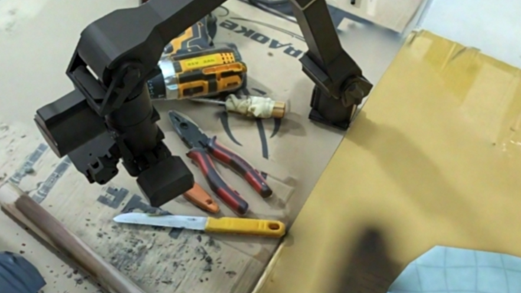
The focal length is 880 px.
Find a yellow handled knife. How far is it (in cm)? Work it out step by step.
Position in the image: (205, 224)
Opposite edges: (113, 218), (284, 229)
Apparent size = √((284 - 113)² + (229 - 218)²) = 171 px
Physical size ≈ 23.9 cm
Depth = focal length · physical size / apparent size = 880 · 23.9 / 171 = 123.0 cm
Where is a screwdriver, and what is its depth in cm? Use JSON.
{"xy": [238, 103], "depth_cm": 136.2}
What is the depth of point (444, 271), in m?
1.238
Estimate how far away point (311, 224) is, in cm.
127.2
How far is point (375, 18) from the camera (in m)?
1.554
